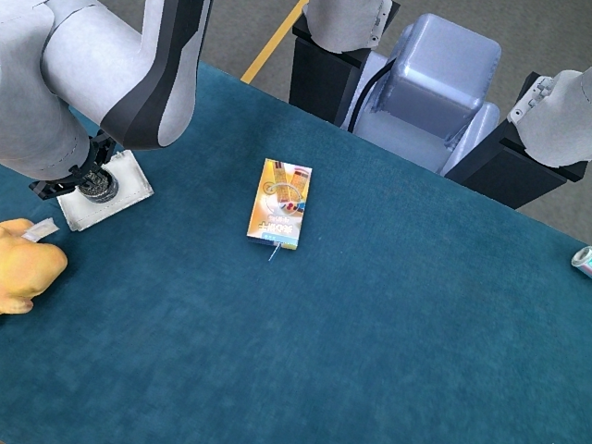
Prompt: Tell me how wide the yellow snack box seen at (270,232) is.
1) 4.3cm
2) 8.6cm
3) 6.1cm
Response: 2)

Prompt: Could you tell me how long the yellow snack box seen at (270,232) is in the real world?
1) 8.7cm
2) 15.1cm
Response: 2)

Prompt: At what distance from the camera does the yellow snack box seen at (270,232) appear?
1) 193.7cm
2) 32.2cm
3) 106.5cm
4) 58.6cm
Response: 4)

